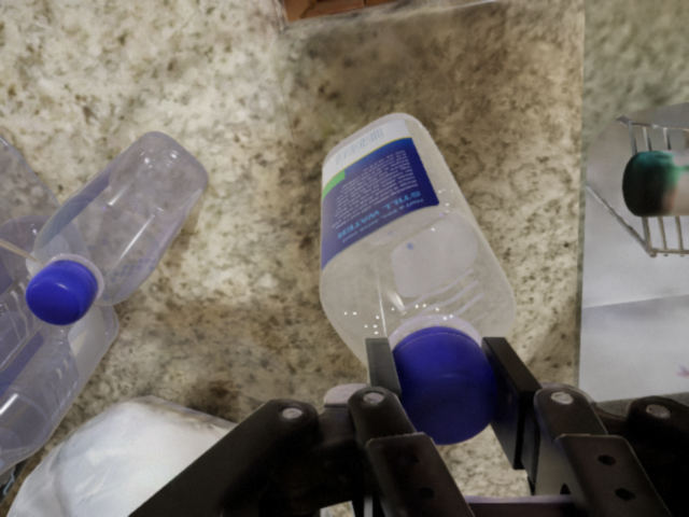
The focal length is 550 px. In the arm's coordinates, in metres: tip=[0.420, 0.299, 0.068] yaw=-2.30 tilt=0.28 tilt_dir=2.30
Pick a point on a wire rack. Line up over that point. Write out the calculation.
Wire rack: at (664, 250)
Where the gripper would land: (401, 184)
Offset right in the image: about 0.251 m
Offset up in the image: about -0.122 m
Image right, in the arm's axes = (cos(yaw), sin(yaw)) = (cos(-2.30), sin(-2.30)) = (-0.666, -0.746)
Image up, in the arm's axes = (-sin(yaw), cos(yaw)) = (0.746, -0.666)
Move = offset right * image right + offset up * image up = 0.251 * (-0.666, -0.746) + (-0.122) * (0.746, -0.666) = (-0.258, -0.106) m
Goal = tip + move = (0.420, 0.299) + (-0.258, -0.106) = (0.162, 0.193) m
Length of the move = sqrt((-0.258)^2 + (-0.106)^2) = 0.279 m
Lined up before the move (within 0.02 m)? 0.279 >= 0.02, so no
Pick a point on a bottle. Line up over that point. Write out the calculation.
Bottle: at (128, 212)
Where the gripper would land: (401, 184)
Offset right in the image: about -0.155 m
Offset up in the image: about -0.018 m
Image right, in the arm's axes = (cos(yaw), sin(yaw)) = (cos(-2.30), sin(-2.30)) = (-0.666, -0.746)
Image up, in the arm's axes = (-sin(yaw), cos(yaw)) = (0.746, -0.666)
Move = offset right * image right + offset up * image up = -0.155 * (-0.666, -0.746) + (-0.018) * (0.746, -0.666) = (0.090, 0.128) m
Goal = tip + move = (0.420, 0.299) + (0.090, 0.128) = (0.510, 0.427) m
Length of the move = sqrt(0.090^2 + 0.128^2) = 0.156 m
Lined up before the move (within 0.02 m)? 0.156 >= 0.02, so no
